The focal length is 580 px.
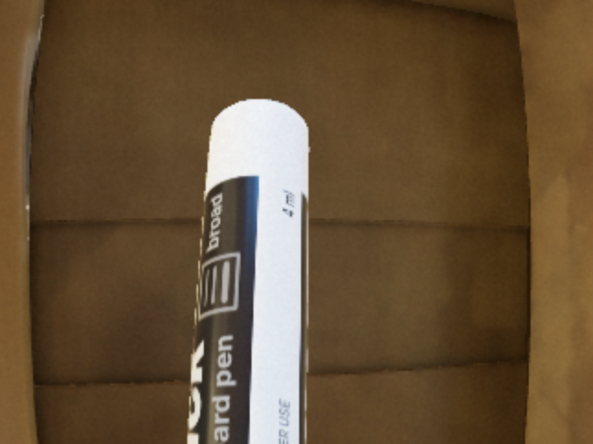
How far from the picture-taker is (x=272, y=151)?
0.097 m

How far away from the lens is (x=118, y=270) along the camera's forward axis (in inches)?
13.99

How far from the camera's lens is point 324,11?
1.327 feet

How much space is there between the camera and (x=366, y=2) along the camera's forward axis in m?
0.415

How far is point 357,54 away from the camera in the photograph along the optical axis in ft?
1.341

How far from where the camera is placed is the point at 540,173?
0.332 meters

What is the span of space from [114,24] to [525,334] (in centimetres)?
38.5

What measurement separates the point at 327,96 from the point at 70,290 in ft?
0.711

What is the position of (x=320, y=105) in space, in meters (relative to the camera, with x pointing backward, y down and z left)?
(-0.397, -0.081, -0.017)

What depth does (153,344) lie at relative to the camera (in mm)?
358

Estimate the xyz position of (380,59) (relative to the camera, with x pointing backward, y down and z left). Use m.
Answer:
(-0.414, -0.121, -0.062)

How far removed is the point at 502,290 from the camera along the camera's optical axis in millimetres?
431

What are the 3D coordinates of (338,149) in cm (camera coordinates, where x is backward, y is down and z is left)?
(-39.8, -5.1, -2.9)

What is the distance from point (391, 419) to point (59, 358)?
0.771 feet

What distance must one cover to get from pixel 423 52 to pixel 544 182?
5.95 inches

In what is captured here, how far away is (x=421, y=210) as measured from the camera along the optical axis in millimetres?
412

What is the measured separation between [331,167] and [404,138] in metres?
0.062
